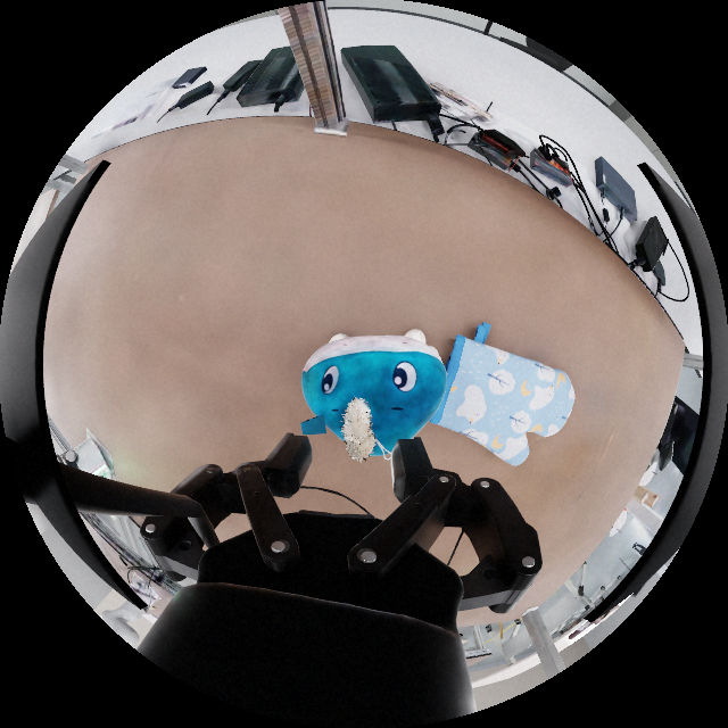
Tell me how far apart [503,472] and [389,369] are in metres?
0.366

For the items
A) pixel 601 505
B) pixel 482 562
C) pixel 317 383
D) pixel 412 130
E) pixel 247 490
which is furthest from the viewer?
pixel 601 505

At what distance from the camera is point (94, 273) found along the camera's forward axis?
0.365 metres

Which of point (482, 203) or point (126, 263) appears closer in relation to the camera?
point (482, 203)

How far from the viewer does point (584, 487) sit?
0.395 metres

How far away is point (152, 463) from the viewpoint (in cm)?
42.4

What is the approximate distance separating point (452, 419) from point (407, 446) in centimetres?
21.5

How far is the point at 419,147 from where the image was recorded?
31.7 centimetres

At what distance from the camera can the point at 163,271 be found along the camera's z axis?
361 millimetres

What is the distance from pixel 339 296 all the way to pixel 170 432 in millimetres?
448

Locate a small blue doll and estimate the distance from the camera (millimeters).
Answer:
(347, 383), 199 millimeters

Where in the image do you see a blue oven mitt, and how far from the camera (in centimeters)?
(530, 391), 33.3 centimeters

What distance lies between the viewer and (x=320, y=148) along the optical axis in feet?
1.060

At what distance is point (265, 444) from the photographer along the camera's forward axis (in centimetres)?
39.8

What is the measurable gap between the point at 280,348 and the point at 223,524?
0.445 meters

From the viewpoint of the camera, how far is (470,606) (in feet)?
0.155

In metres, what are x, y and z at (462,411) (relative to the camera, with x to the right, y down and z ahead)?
(0.139, 0.067, 0.334)

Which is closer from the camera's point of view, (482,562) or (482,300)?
(482,562)

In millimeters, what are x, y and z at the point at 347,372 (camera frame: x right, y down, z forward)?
(-13, 7, 202)
